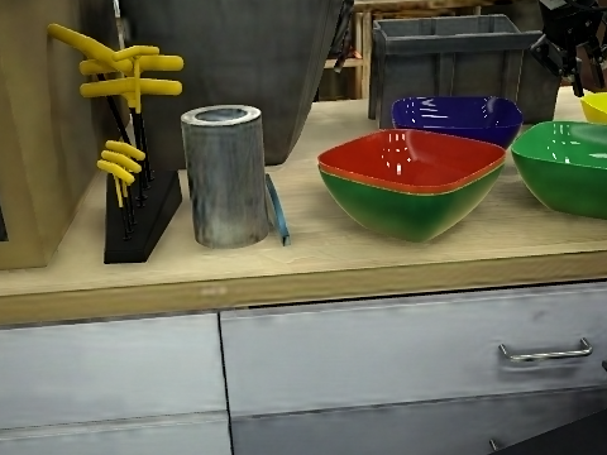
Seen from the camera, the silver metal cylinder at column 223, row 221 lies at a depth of 81.0 centimeters.
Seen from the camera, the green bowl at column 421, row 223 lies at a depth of 76.8 centimeters.
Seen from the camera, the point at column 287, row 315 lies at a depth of 77.5 centimeters.
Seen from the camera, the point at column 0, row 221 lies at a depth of 76.8 centimeters.
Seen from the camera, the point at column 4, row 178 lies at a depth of 74.9 centimeters.
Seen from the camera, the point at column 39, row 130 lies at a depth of 80.6 centimeters.
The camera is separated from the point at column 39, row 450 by 82.4 centimeters.
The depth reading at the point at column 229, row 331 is 77.7 centimeters.
